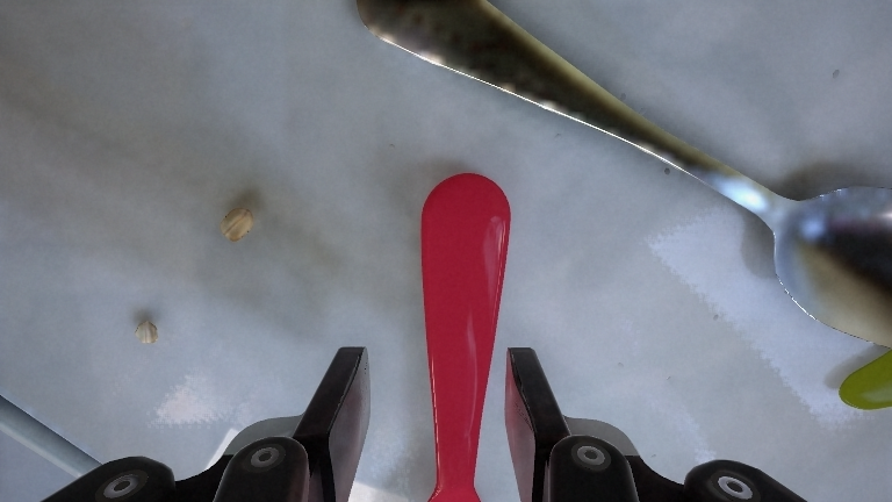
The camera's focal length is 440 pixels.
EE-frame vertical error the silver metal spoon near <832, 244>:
0.034 m up
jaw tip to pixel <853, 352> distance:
0.124 m
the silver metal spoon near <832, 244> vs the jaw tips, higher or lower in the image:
Higher
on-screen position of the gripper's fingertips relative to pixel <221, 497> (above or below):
Above
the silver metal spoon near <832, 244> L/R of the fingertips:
Right
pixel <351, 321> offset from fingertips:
0.025 m to the left; 0.010 m up; 0.016 m forward
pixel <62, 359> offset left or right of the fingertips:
0.118 m to the left
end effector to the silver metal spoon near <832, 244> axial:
0.008 m
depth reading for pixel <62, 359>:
0.139 m
